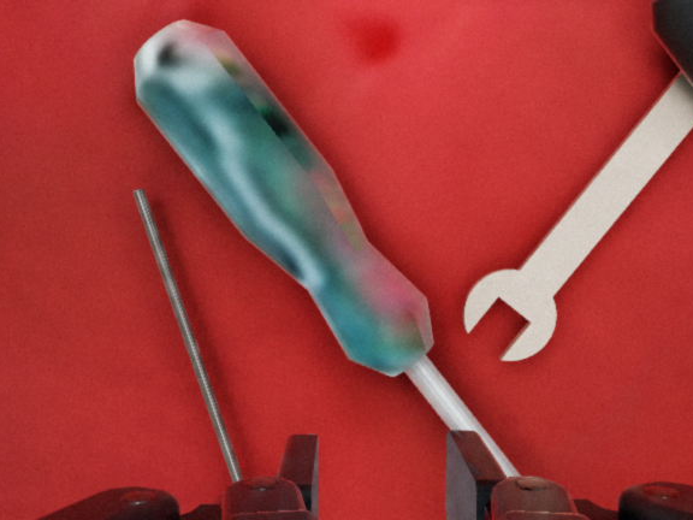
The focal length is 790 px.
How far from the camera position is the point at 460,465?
14.9 cm

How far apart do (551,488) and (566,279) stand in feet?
0.299

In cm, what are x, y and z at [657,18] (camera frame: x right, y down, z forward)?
(7.4, -5.7, 18.6)

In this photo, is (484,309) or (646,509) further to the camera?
(484,309)

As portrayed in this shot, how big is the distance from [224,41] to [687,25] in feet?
0.353

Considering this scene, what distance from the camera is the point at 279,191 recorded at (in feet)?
0.599

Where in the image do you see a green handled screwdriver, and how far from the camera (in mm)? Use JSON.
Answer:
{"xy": [265, 187], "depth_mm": 182}

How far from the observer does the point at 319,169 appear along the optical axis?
0.616 ft

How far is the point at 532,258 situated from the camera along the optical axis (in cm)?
20.5

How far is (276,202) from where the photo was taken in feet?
0.599

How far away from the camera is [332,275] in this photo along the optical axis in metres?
0.188

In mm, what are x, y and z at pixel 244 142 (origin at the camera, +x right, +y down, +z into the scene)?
(-23, -27, 182)

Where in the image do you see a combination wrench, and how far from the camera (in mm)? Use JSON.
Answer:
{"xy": [527, 299], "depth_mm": 206}

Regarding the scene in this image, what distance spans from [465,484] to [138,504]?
2.34 inches

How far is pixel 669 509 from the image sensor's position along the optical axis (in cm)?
11.2

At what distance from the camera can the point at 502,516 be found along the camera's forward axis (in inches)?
4.02

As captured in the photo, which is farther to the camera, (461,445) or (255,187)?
(255,187)

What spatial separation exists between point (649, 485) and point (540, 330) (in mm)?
86

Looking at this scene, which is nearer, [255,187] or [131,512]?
[131,512]
